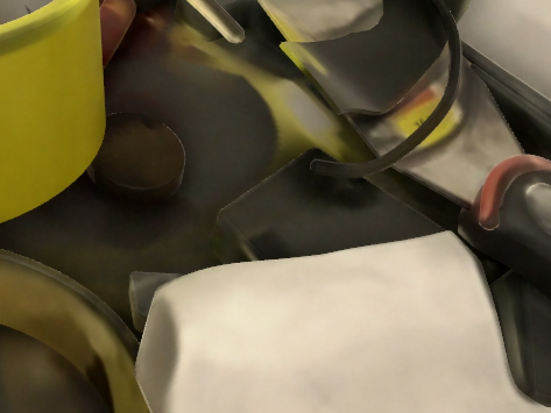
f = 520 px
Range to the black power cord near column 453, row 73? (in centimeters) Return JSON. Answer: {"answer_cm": 17.1}
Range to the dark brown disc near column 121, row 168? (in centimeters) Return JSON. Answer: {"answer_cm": 15.8}
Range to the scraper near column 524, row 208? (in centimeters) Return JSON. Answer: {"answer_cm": 15.4}
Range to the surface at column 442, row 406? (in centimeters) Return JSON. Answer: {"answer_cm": 12.5}
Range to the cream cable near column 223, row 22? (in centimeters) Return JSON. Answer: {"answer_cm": 14.2}
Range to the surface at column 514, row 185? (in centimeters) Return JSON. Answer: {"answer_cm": 15.7}
